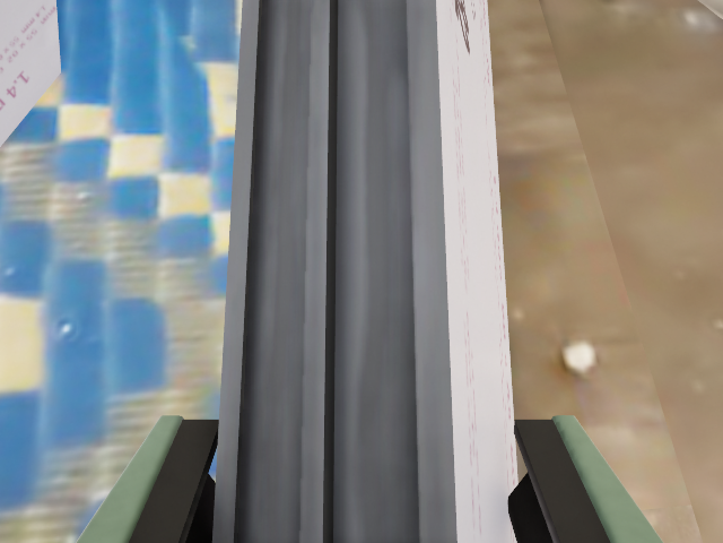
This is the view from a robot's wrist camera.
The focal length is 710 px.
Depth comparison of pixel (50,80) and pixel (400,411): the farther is pixel (50,80).
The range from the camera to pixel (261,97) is 150mm.
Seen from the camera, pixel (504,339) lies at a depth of 169mm.
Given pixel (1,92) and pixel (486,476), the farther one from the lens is pixel (1,92).
